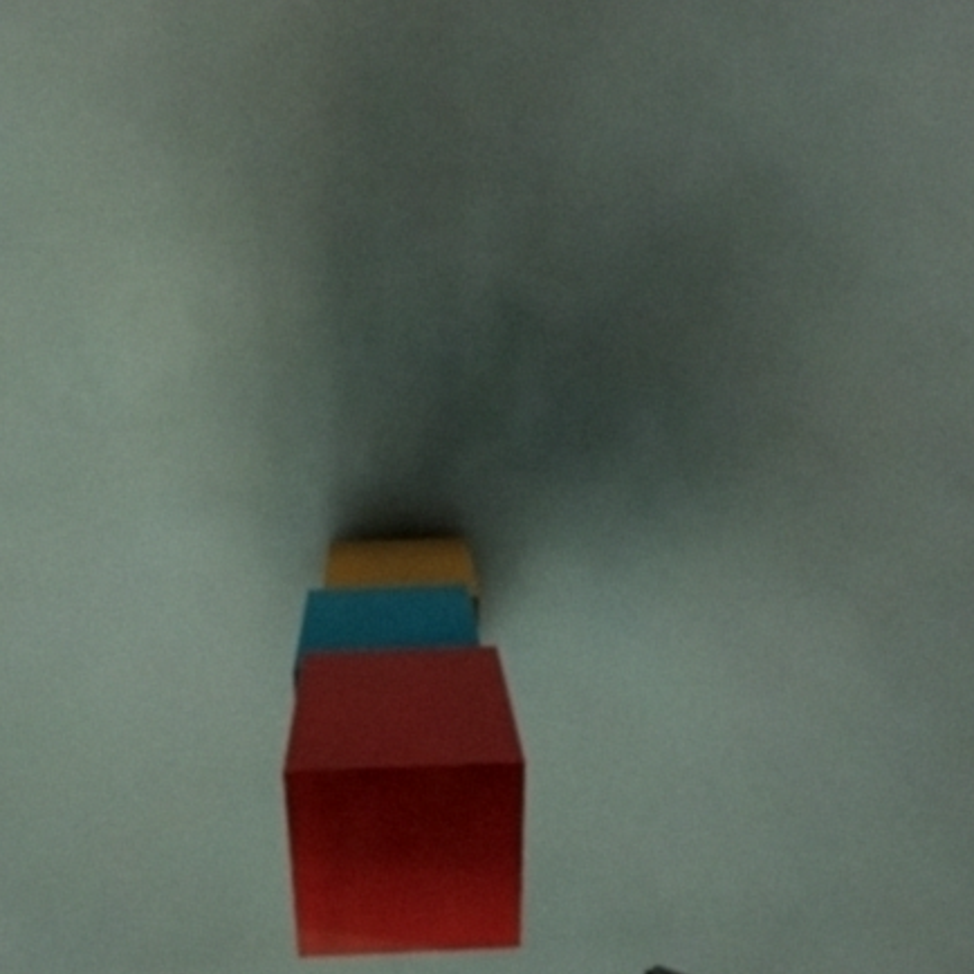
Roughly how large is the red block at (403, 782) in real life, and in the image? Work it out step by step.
Physical size ≈ 5.5 cm
Edges: (399, 648), (410, 953)
Size in pixels = √((410 - 399)² + (953 - 648)²) = 305 px
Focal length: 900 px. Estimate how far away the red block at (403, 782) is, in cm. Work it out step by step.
Depth = focal length · physical size / size in pixels = 900 · 5.5 / 305 = 16.2 cm
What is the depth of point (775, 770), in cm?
29.6
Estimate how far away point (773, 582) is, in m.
0.27
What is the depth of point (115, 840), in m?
0.30
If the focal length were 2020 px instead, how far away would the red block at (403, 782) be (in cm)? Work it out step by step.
Depth = focal length · physical size / size in pixels = 2020 · 5.5 / 305 = 36.4 cm
